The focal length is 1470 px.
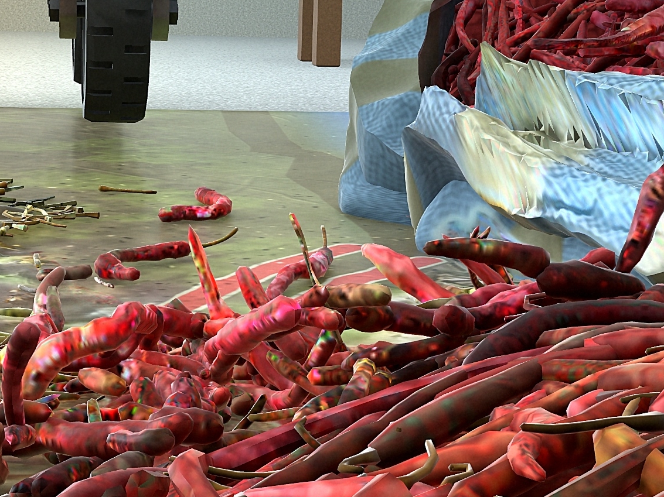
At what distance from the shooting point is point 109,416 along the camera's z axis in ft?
1.46

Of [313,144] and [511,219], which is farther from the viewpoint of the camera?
[313,144]

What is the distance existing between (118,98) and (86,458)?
0.69m

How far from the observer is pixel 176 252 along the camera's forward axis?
69.2 cm

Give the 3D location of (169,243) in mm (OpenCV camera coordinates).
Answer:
(-77, -2, 692)

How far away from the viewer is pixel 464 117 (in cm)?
64.8

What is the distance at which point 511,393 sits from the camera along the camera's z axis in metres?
0.34

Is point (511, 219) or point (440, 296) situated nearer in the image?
point (440, 296)

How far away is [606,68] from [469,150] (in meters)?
0.25

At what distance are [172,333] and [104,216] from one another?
0.34m

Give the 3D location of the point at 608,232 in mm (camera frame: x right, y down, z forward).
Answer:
(115, -7, 609)

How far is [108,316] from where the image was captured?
0.58 meters

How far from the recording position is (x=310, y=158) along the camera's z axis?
3.592ft

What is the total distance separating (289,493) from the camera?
30.7 centimetres

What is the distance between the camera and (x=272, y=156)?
109.8 cm

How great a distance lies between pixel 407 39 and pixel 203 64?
147.4 centimetres

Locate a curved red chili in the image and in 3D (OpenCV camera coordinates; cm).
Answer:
[213,212], at (-6.5, -2.0, 80.5)

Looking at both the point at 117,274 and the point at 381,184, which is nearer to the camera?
the point at 117,274
